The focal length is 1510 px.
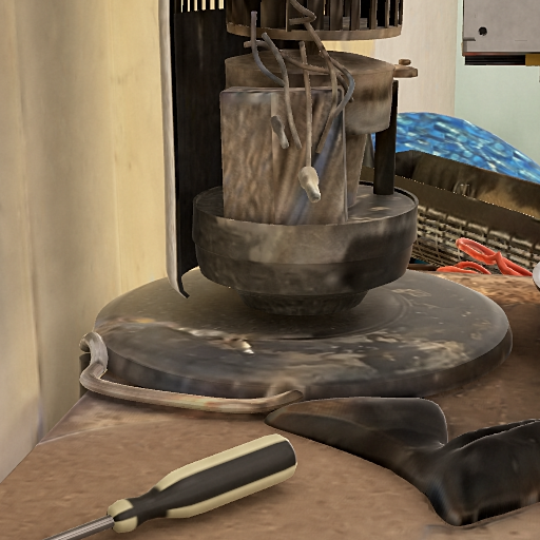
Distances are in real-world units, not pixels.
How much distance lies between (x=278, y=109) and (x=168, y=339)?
13.5 cm

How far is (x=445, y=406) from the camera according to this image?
2.460 feet

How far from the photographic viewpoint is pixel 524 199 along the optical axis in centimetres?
162.2

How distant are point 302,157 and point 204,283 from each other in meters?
0.152

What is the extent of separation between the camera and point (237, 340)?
2.606ft

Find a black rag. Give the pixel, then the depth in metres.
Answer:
(385, 436), 0.688 metres

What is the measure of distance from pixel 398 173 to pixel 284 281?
101.4 cm

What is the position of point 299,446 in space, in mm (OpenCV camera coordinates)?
(14, 82, 700)

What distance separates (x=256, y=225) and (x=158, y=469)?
0.522 feet

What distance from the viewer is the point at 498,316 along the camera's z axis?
0.844 metres

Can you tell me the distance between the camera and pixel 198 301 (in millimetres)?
863

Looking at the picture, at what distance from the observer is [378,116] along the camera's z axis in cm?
80.2

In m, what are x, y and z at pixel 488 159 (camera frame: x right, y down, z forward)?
(0.292, -0.147, 2.025)

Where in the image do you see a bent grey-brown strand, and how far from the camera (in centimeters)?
(92, 363), 79.5 centimeters

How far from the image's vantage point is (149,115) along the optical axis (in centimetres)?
108.5

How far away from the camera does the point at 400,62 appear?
0.817 meters
